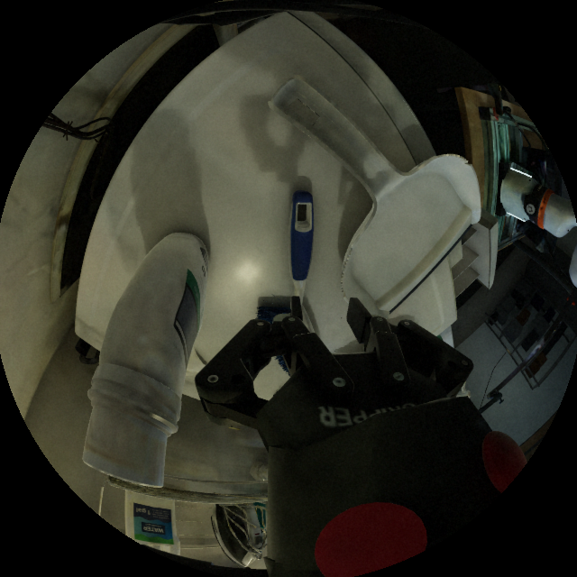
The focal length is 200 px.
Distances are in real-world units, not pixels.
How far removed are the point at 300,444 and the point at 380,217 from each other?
0.809 ft

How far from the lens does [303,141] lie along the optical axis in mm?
167

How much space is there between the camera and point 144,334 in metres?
0.107

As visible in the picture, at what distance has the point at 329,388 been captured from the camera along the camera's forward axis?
0.210 ft

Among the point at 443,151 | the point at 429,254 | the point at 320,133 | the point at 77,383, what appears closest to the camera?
the point at 320,133

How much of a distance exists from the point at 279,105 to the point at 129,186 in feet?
0.589

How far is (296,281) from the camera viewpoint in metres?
0.238

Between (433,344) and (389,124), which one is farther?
(389,124)

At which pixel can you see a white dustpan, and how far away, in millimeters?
(451, 196), 207 millimeters

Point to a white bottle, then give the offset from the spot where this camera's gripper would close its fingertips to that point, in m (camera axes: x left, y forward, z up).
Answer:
(173, 270), offset (0.127, -0.013, 0.031)

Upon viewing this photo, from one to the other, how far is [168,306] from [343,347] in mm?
332

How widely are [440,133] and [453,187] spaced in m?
1.508

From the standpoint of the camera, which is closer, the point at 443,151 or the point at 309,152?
the point at 309,152

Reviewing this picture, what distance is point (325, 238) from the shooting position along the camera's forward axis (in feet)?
0.777

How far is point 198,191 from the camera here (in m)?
0.183

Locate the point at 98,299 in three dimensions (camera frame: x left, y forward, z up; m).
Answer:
(0.319, 0.237, -0.019)

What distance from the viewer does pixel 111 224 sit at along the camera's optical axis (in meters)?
0.176

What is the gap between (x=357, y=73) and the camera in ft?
0.385

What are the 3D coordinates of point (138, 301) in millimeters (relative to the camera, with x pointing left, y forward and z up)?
(107, 118, -9)
